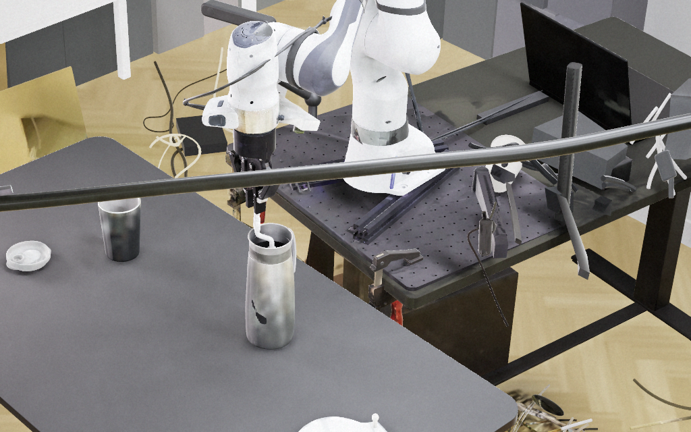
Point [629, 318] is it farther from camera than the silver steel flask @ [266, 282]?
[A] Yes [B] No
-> [A]
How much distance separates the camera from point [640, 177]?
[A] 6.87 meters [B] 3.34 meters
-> [B]
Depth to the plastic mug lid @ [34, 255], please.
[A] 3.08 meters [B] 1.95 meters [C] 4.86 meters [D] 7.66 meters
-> [A]
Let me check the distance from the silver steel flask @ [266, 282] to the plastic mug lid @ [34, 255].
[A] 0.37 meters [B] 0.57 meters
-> [B]
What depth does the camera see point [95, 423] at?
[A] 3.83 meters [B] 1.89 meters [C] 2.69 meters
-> [C]
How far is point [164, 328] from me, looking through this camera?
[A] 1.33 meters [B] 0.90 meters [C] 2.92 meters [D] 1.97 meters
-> [C]
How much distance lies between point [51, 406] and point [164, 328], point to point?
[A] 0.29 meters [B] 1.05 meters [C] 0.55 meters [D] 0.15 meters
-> [A]
